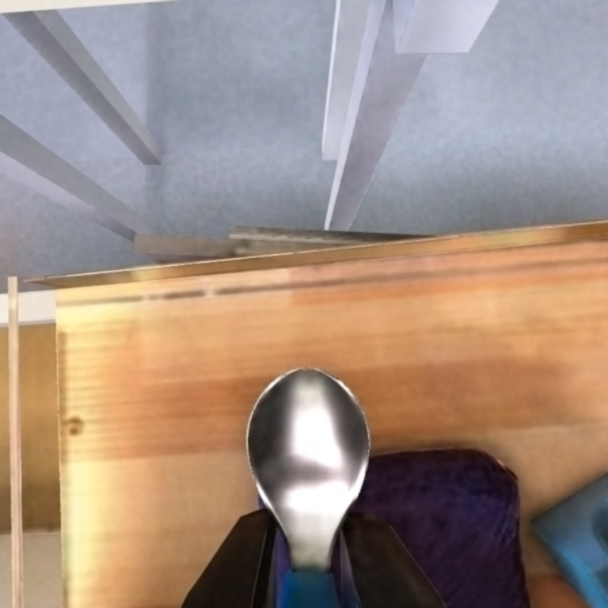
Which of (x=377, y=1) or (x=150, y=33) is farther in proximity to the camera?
(x=150, y=33)

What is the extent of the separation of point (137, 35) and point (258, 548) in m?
1.032

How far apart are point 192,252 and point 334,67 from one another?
455 millimetres

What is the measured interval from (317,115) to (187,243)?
2.294ft

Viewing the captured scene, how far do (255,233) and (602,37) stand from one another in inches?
42.84

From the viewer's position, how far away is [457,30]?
161 mm

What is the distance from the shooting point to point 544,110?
0.729m

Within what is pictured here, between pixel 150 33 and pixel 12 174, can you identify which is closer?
pixel 12 174

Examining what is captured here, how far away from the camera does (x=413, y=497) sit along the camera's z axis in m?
0.119

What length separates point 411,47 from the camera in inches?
6.70

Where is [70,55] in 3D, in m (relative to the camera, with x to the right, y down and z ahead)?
(-0.320, -0.339, 0.440)

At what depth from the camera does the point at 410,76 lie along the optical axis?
24.7 centimetres

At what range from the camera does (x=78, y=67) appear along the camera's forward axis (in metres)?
0.459

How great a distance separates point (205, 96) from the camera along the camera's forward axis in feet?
2.416

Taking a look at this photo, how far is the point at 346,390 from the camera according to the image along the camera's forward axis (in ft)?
0.268

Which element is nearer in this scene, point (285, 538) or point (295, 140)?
point (285, 538)

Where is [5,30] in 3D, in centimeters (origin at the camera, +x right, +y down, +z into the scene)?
(-69.9, -63.9, 75.2)

